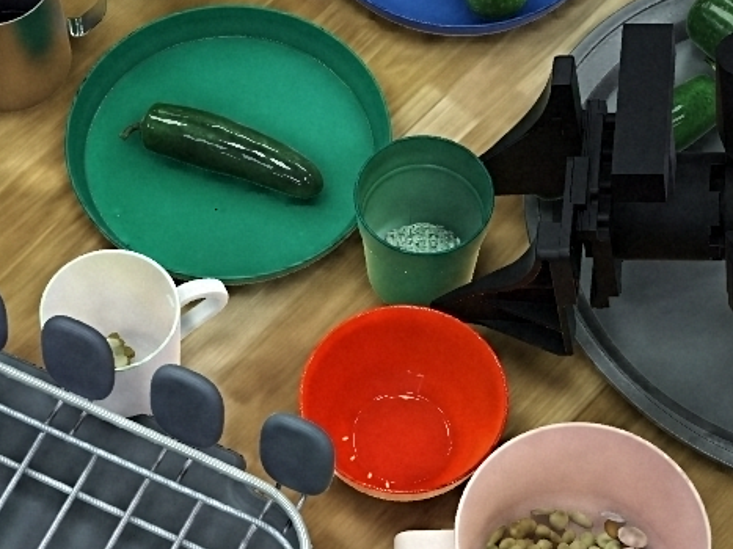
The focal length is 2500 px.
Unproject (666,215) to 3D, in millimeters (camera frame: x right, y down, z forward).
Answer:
(153, -30, 1272)

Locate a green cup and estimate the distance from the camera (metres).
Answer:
[388, 179], 1.363 metres

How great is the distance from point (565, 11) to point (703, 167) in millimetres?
241

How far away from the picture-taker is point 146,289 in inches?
52.29

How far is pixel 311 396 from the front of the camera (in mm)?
1317

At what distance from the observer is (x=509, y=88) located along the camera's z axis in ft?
4.790

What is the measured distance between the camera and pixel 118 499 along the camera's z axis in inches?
51.20

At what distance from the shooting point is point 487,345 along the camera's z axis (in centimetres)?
131.5

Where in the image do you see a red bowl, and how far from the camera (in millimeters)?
[394, 374], 1354 millimeters

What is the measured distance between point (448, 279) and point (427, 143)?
0.075 m

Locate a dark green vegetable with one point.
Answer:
[178, 127]

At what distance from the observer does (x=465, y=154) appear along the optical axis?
1343 millimetres

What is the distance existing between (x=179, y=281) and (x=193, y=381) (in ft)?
0.642

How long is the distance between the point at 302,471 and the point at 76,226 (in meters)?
0.263

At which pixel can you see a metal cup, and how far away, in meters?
(24, 44), 1.397 meters

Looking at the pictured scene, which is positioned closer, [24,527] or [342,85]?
[24,527]

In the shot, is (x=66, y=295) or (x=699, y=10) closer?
(x=66, y=295)

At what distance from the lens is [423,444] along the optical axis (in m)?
1.343

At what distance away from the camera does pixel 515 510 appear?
130.9 centimetres

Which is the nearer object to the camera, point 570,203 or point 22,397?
point 570,203

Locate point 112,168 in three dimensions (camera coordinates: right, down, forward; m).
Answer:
(-0.145, -0.061, 1.427)
